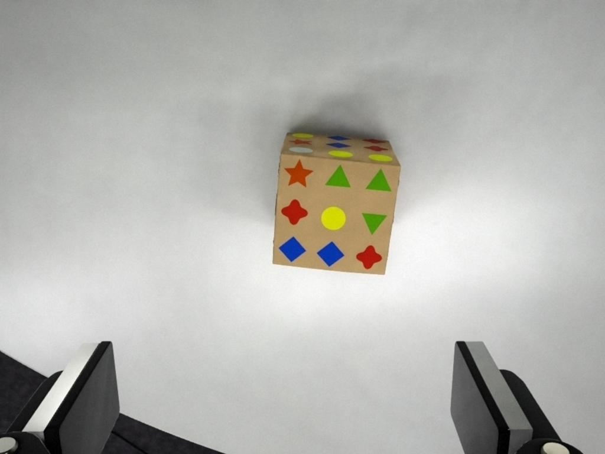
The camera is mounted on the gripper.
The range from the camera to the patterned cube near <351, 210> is 27.9 centimeters.
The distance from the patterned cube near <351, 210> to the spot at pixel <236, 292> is 10.7 centimeters.
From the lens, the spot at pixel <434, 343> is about 36.0 centimeters away.
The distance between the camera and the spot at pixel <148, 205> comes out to 34.0 centimeters.
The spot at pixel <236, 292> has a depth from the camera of 35.5 centimeters.
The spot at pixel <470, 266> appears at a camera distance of 34.3 centimeters.
